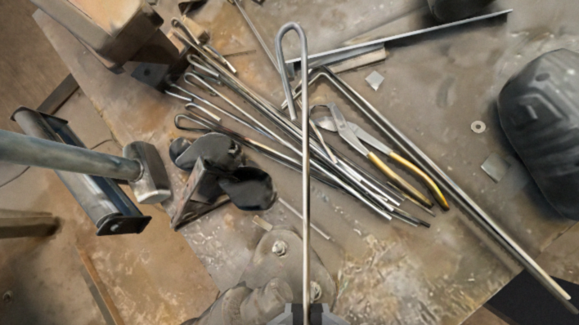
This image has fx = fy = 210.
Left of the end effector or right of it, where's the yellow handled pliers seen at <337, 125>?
Right, I think.
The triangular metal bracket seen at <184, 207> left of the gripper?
Yes
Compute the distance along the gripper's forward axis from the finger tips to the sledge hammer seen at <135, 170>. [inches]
That'd be 5.6 inches.
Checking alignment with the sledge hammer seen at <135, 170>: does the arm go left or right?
Left, no doubt.
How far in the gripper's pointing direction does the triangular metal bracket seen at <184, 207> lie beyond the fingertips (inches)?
5.4 inches along the approach axis.
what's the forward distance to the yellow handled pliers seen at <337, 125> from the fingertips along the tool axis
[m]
0.134 meters in the pointing direction.
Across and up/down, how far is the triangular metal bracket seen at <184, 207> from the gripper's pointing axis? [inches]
To line the gripper up with the triangular metal bracket seen at <184, 207> in its own frame, it should move 7.1 inches to the left and 3.2 inches up.
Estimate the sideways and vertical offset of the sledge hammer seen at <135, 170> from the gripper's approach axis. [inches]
The gripper should go 10.4 inches to the left and 5.4 inches up.
